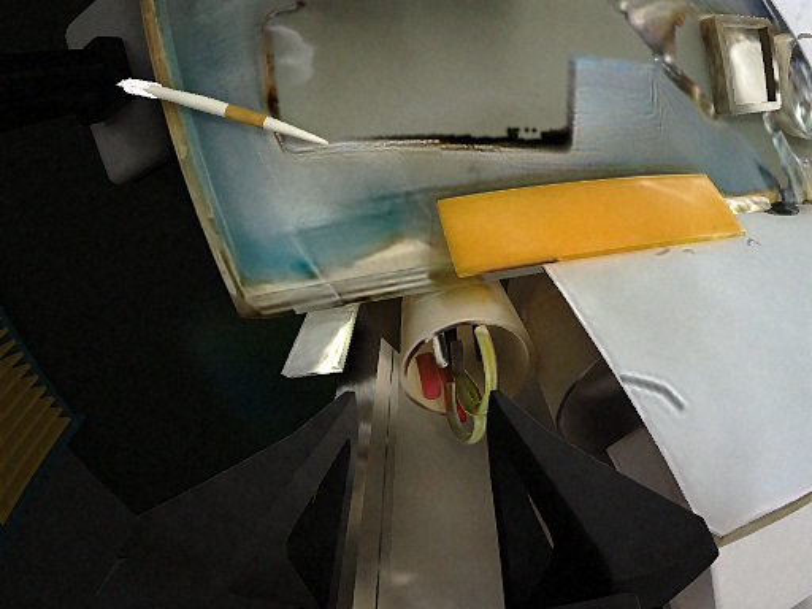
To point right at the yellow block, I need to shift 9.4 centimeters to the right and 3.3 centimeters up.
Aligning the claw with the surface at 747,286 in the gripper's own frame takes 15.2 centimeters to the right and 3.0 centimeters up.
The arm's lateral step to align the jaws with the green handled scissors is 3.0 centimeters to the right.
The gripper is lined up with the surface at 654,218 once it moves 13.0 centimeters to the right and 4.3 centimeters up.
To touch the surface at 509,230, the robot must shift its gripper 4.5 centimeters to the right, 2.9 centimeters up and 10.1 centimeters forward.
